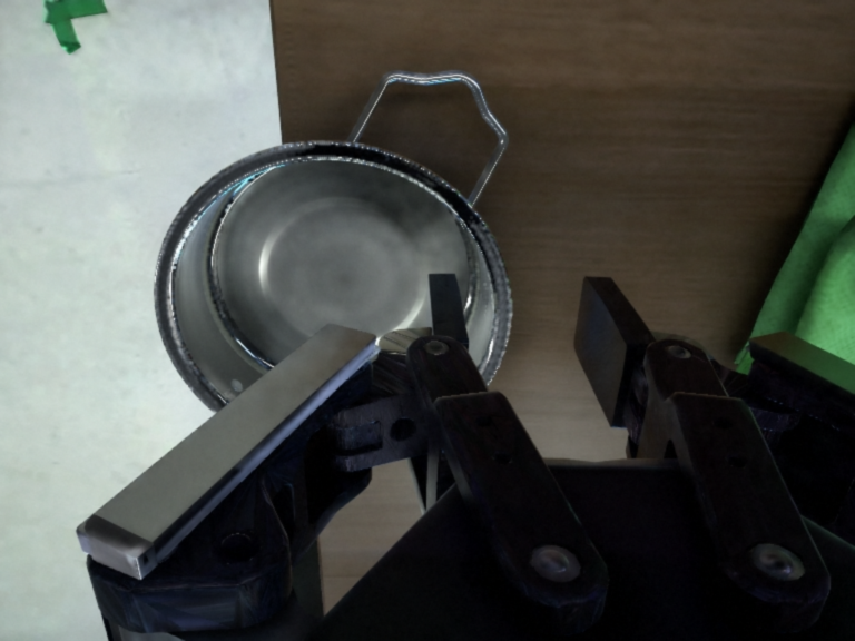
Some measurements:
How far does the hand need to go straight ahead to be even with the spot at 726,264?
The gripper's remaining advance to be level with the spot at 726,264 is 40 mm.
Self-check: in my camera frame, up or down to aim at the spot at 409,165?
As shown by the wrist cam, the gripper reaches the spot at 409,165 in aim by moving up.
Along the gripper's pointing direction, would the spot at 392,471 lie beyond a 100 mm advance? (yes/no)
no
what's the forward distance to the spot at 409,165 from the fingertips along the approach axis
Ignoring sideways offset, the spot at 409,165 is ahead of the fingertips along the tool axis by 8 mm.
Calculate the gripper-frame translation, excluding approach, that aligns the gripper with the spot at 392,471.
Aligning the claw with the spot at 392,471 in the tool frame takes 36 mm to the left and 88 mm down.
My fingers vs the spot at 409,165: how far apart, left to right?
The side-to-side move that centers the gripper on the spot at 409,165 is 28 mm to the left.
